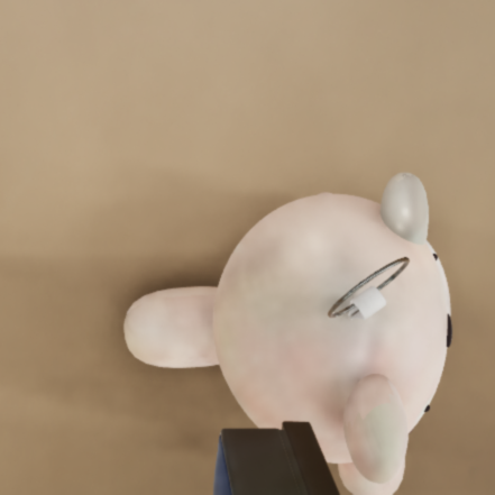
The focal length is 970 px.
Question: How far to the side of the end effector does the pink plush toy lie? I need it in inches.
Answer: Right 2.9 inches

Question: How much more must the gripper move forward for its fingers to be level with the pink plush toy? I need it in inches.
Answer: About 3.3 inches

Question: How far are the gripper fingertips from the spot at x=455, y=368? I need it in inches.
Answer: About 8.6 inches

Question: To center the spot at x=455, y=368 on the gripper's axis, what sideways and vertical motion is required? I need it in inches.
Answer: Right 5.0 inches and down 1.9 inches

